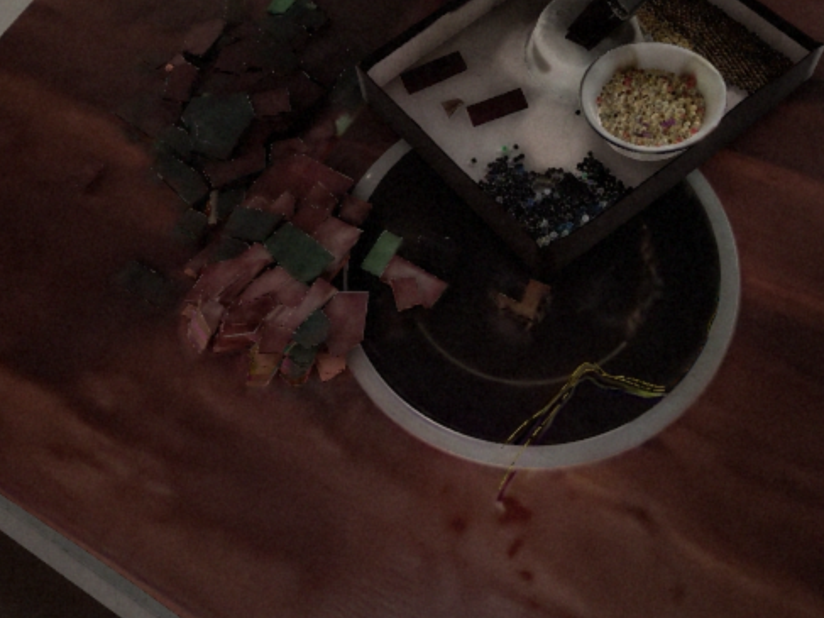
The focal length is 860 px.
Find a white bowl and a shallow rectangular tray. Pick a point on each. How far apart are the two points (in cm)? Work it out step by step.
White bowl: pixel (694, 61), depth ≈ 69.2 cm
Shallow rectangular tray: pixel (506, 14), depth ≈ 79.7 cm
Difference in the image plane ≈ 15.5 cm
Depth difference = 79.7 − 69.2 = 10.5 cm
Distance = √(difference in the image plane² + depth difference²) = √(15.5² + 10.5²) = 18.7 cm
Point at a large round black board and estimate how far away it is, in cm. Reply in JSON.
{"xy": [418, 354], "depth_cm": 65.6}
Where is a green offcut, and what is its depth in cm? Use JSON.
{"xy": [302, 246], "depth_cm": 68.6}
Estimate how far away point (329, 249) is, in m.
0.685
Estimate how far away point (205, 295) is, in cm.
68.0
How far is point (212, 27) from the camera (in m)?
0.830
